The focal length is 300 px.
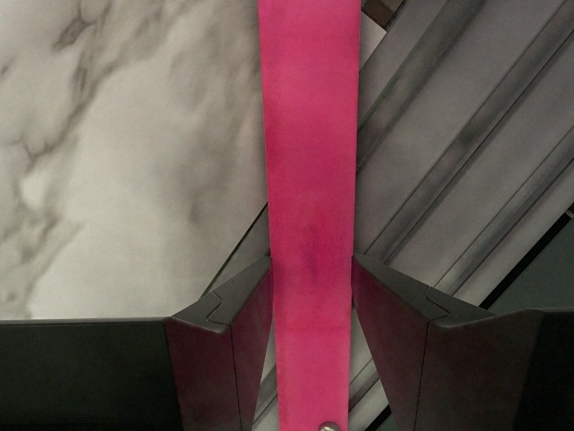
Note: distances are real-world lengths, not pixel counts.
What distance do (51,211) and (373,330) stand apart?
11.5cm

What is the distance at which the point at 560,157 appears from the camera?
0.111 m

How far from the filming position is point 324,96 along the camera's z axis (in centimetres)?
9.0

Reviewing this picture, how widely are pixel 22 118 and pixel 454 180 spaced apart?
0.488ft

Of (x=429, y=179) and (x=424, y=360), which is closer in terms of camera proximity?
(x=424, y=360)

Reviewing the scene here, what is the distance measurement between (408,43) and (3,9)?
5.01 inches

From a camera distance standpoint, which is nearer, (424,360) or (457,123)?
(424,360)

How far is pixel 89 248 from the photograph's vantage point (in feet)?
0.364

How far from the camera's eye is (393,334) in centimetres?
7.2

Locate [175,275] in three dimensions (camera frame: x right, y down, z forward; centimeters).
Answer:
(-4.1, 2.2, 11.3)

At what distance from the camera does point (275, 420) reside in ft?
0.425

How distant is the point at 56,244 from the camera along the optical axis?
4.36 inches

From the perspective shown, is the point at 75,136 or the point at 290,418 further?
the point at 290,418

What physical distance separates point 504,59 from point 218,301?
0.377 ft

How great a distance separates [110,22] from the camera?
95mm

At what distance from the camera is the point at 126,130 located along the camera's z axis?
102 mm

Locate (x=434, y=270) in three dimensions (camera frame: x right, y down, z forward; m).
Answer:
(0.055, 0.021, 0.115)

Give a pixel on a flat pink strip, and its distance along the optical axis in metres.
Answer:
[319,156], 0.095 metres
